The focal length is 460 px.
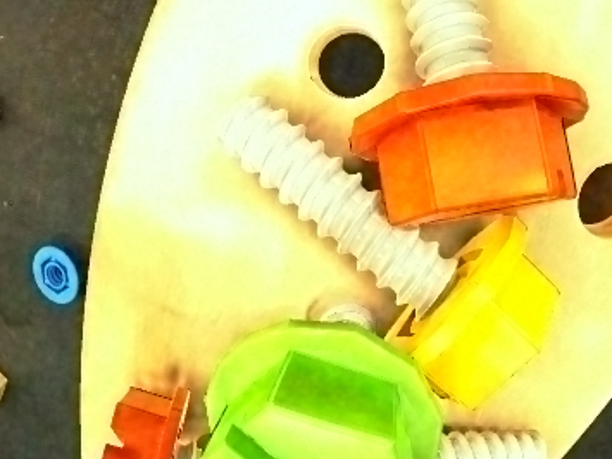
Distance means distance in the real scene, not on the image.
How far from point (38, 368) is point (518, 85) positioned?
0.339 m

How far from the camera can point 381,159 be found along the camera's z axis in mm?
64

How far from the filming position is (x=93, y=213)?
24.0 cm

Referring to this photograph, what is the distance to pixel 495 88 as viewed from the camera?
0.045 metres

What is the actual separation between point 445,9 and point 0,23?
0.887 ft

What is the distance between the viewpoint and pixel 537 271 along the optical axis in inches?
2.51

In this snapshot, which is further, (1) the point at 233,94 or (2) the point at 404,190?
(1) the point at 233,94

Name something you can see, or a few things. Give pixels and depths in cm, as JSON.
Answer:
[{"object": "orange screw", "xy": [468, 109], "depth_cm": 5.1}, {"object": "green screw", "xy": [283, 428], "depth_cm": 4.5}, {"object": "yellow screw", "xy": [450, 311], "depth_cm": 5.5}]

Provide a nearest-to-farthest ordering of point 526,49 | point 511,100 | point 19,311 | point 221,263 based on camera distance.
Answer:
point 511,100
point 526,49
point 221,263
point 19,311

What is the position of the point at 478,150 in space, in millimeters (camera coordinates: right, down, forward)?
(19, -9, 50)

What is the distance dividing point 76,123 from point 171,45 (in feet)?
0.578

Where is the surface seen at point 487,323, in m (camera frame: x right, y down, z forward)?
(0.024, 0.012, 0.057)

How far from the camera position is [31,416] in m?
0.304

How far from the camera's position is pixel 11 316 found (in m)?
0.275

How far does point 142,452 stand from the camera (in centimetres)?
8.0

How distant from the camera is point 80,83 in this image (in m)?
0.220

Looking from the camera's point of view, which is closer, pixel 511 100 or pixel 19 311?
pixel 511 100

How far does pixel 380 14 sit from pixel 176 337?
7.7 cm
